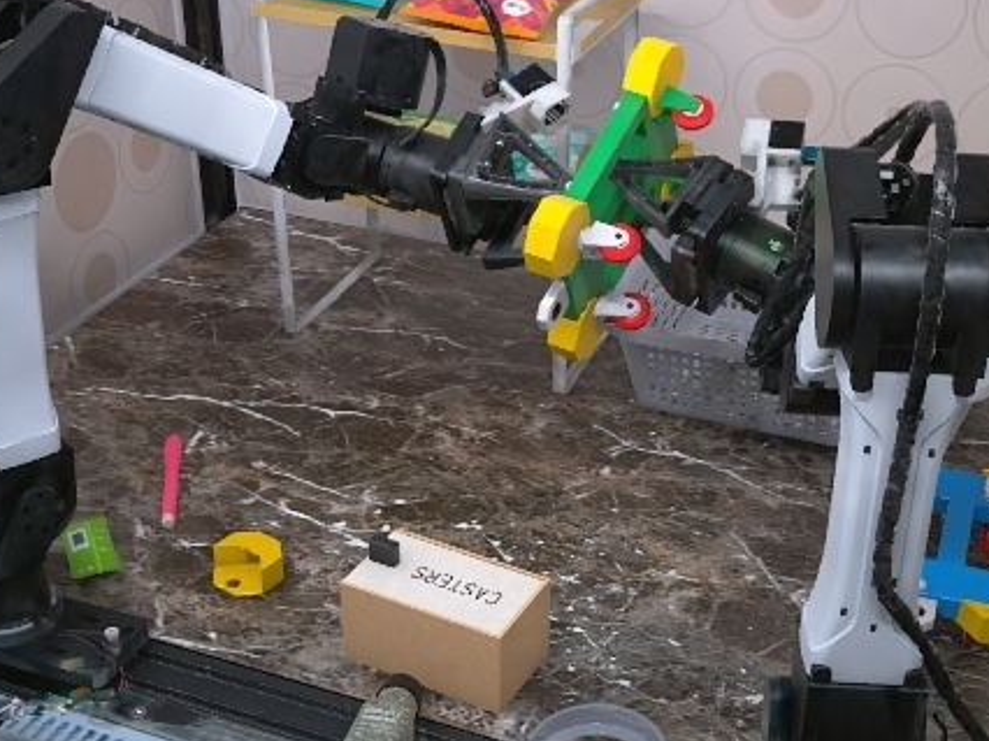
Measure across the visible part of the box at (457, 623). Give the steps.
True span: about 16.1 cm
Edge pixels: (339, 584), (547, 654)
Span in pixels = sqrt((547 - 339)^2 + (654 - 584)^2) = 219 px
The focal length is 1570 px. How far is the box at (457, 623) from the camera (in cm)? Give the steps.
Distance from the camera = focal length * true span / span in pixels = 1570 * 16.1 / 219 = 115.4 cm
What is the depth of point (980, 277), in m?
0.765
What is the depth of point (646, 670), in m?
1.144
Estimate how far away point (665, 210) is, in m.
1.102
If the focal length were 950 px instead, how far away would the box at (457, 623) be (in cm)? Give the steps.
Distance from the camera = focal length * true span / span in pixels = 950 * 16.1 / 219 = 69.8 cm
